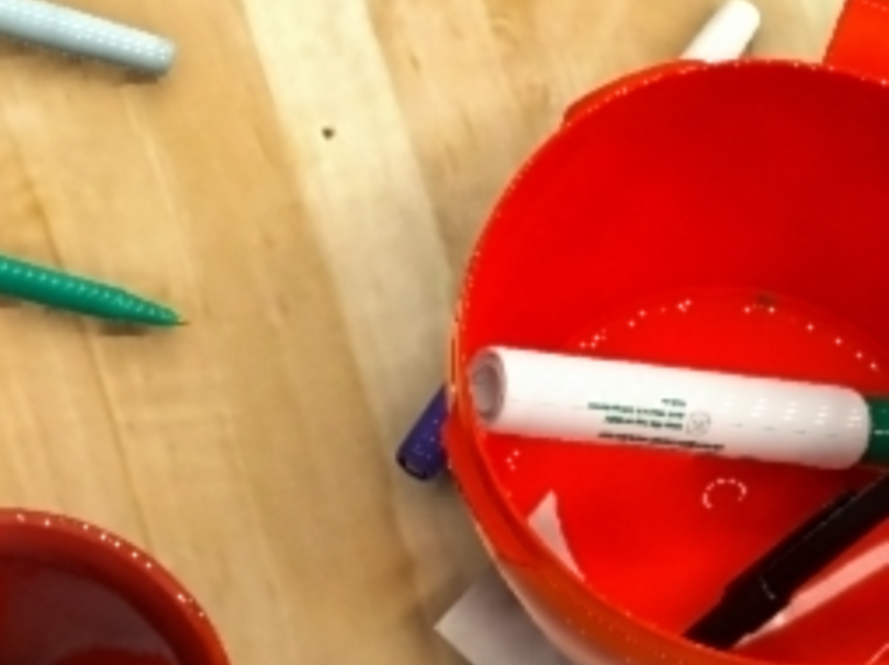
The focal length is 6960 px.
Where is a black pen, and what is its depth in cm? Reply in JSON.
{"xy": [824, 537], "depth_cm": 143.8}
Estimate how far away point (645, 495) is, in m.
1.48
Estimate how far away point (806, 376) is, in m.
1.50
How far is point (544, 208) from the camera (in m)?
1.46
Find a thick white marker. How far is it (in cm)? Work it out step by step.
Pixel: (775, 432)
Endpoints: (664, 450), (673, 368)
Apparent span = √((673 - 664)² + (450 - 368)²) = 82 px
Real span ≈ 1.7 cm
Distance from the camera = focal length · real span / apparent span = 6960 · 1.7 / 82 = 144.3 cm
